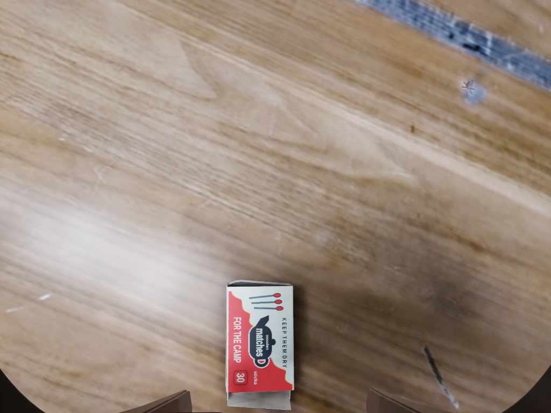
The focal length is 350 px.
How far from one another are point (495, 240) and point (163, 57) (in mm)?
226

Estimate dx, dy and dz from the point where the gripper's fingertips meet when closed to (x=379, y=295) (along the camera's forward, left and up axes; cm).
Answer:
(5.5, -5.9, 2.9)

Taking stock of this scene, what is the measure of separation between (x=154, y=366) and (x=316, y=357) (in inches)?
3.51

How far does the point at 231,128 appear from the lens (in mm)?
205

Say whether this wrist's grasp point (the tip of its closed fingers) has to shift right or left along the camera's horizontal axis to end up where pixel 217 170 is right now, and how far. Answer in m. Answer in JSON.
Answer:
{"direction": "left", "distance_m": 0.035}

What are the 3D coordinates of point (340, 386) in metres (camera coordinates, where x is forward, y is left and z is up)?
(0.196, -0.037, -0.101)

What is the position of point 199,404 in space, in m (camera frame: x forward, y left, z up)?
(0.190, 0.041, -0.108)

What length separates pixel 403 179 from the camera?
20.9 centimetres

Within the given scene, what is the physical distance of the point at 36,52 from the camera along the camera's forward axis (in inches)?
7.89

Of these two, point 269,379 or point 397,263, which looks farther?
point 397,263

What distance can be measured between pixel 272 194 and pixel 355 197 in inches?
1.96

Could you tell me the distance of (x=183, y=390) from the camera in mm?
142

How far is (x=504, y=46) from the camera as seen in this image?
222 millimetres

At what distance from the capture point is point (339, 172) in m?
0.207

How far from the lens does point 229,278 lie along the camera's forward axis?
0.646ft

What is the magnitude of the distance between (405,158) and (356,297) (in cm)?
8.8

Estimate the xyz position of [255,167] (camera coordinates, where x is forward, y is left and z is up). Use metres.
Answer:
(0.204, 0.012, 0.023)

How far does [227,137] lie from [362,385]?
0.161 m

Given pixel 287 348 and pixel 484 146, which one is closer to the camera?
pixel 287 348

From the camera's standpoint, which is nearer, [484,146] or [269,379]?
[269,379]

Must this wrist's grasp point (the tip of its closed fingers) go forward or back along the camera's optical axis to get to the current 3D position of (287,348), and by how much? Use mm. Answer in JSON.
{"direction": "forward", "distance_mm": 36}

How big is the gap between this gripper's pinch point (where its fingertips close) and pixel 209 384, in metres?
0.060

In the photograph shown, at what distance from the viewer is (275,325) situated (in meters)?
0.183

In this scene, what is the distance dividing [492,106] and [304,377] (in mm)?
199

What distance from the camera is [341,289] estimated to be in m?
0.201
